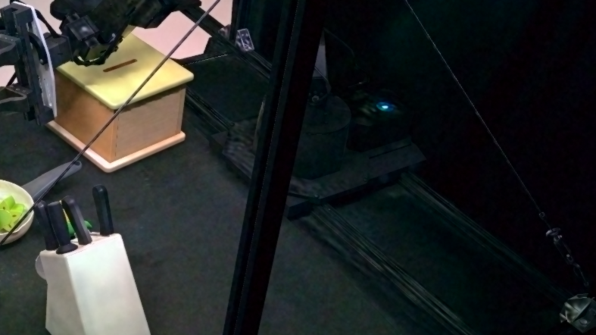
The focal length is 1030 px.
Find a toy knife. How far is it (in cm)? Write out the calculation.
Location: (104, 211)
Edges: (101, 236), (104, 185)
Apparent span = √((104 − 101)² + (236 − 185)²) = 51 px
Actual span ≈ 5.5 cm
Distance from the camera = focal length × actual span / apparent span = 1030 × 5.5 / 51 = 111.1 cm
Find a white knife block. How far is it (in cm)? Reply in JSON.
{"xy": [88, 322], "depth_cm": 108.2}
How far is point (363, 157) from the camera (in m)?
1.468
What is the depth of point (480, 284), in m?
1.329
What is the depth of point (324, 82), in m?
1.328
